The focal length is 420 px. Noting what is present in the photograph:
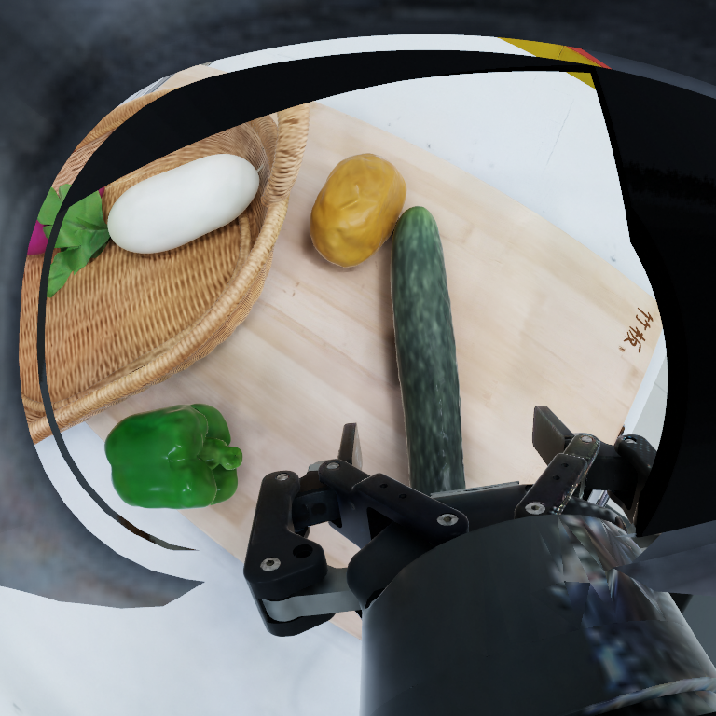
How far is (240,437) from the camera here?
27.9 centimetres

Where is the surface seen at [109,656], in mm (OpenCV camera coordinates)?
(-228, 256, 256)

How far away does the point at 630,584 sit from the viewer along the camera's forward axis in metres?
0.06

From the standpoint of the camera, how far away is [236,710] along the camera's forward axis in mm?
244

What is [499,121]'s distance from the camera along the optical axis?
0.36 m

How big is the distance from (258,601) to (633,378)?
0.30 m

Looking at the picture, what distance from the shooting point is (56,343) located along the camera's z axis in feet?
0.98

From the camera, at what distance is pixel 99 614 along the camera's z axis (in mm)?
266

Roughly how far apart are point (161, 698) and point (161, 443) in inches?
9.70

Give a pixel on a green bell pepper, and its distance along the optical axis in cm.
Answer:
(186, 447), 22.8 cm

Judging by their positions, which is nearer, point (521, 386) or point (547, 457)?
point (547, 457)

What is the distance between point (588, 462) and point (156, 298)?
30.5cm

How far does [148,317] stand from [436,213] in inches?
9.40

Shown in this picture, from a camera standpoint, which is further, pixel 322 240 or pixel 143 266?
pixel 143 266

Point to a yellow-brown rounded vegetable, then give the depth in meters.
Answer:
(350, 192), 0.252 meters

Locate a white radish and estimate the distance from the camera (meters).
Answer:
[199,199], 0.273 meters

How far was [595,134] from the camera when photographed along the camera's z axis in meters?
0.36

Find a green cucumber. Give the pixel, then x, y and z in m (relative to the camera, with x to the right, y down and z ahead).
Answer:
(421,283), at (0.039, -0.046, 0.256)

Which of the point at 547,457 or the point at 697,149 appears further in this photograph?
the point at 547,457

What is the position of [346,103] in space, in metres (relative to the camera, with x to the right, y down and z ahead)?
(-0.016, -0.262, 0.375)

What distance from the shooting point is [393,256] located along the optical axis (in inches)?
10.83
